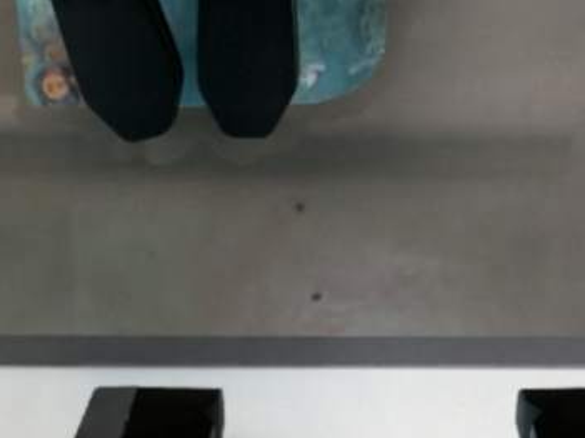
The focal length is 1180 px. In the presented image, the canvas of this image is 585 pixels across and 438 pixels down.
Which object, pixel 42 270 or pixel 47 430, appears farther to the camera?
pixel 42 270

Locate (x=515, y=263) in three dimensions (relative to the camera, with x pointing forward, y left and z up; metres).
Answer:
(1.127, -0.214, -0.043)

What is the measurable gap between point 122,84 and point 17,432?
640 mm

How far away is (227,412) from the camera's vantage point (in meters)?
0.413

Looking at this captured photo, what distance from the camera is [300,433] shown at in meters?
0.415

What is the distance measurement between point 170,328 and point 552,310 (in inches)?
14.71

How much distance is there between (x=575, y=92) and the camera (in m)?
1.062

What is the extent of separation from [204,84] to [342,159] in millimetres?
154

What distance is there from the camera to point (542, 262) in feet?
3.690

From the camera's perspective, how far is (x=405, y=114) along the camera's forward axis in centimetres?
107.7

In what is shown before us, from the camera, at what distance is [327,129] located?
3.560 ft

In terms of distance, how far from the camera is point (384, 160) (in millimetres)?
1094

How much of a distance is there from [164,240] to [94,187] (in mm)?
83

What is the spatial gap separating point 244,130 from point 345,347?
635 mm

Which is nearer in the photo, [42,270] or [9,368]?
[9,368]

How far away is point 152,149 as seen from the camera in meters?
1.099

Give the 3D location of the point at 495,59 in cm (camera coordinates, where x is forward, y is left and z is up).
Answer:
(105.4, -18.3, 14.4)

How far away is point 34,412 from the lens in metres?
0.416

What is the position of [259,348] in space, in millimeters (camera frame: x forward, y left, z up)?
(420, 12, -46)

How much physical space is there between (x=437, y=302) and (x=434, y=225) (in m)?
0.080

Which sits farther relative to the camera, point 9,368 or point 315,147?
point 315,147
